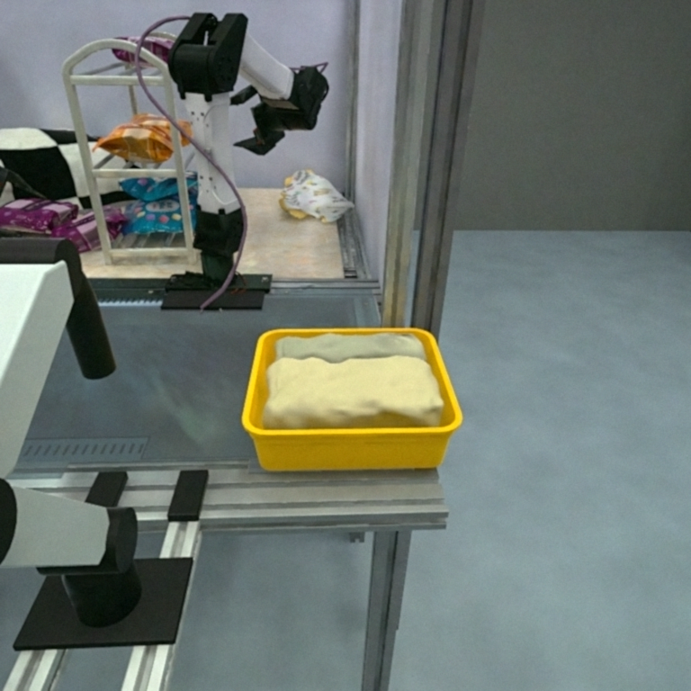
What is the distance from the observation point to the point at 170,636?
1.396 ft

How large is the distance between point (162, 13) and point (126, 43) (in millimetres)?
674

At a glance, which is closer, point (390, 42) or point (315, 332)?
point (315, 332)

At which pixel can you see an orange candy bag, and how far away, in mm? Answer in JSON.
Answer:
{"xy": [153, 140], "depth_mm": 1046}

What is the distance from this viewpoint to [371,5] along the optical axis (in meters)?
1.139

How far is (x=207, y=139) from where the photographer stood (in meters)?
0.858

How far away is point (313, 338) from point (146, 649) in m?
0.394

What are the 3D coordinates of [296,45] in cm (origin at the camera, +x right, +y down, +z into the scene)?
(-14.2, -86.7, 148.5)

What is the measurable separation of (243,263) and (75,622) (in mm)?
804

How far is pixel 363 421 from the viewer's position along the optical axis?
0.569 m

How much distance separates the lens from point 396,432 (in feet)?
1.788

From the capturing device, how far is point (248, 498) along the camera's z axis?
0.562m

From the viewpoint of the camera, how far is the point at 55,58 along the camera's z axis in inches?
57.71

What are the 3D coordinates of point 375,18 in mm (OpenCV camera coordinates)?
(62, -673, 1058)

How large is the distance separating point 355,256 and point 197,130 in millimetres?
545

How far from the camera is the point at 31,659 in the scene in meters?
0.416

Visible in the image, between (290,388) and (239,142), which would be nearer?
(290,388)

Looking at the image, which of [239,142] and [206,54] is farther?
[239,142]
